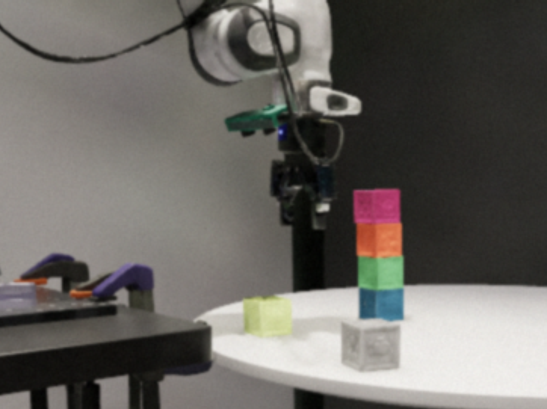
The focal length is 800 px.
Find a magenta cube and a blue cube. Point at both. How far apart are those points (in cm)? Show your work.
Magenta cube: pixel (366, 204), depth ≈ 128.4 cm
Blue cube: pixel (392, 308), depth ≈ 131.7 cm
Offset in the image plane ≈ 17.4 cm
Depth offset = 131.7 - 128.4 = 3.3 cm
Straight-line distance = √(offset in the image plane² + depth offset²) = √(17.4² + 3.3²) = 17.7 cm
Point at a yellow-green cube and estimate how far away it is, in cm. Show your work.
Pixel: (268, 316)
Edge pixels: (243, 316), (291, 316)
Size in pixels = 291 - 243 = 48 px
True size ≈ 7.5 cm
Depth = focal length · true size / size in pixels = 800 · 7.5 / 48 = 125.0 cm
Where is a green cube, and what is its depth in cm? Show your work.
Pixel: (387, 279)
Edge pixels: (358, 272), (403, 272)
Size in pixels = 403 - 358 = 45 px
True size ≈ 7.4 cm
Depth = focal length · true size / size in pixels = 800 · 7.4 / 45 = 131.6 cm
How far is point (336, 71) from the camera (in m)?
2.497
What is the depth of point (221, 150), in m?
2.345
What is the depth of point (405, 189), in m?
2.312
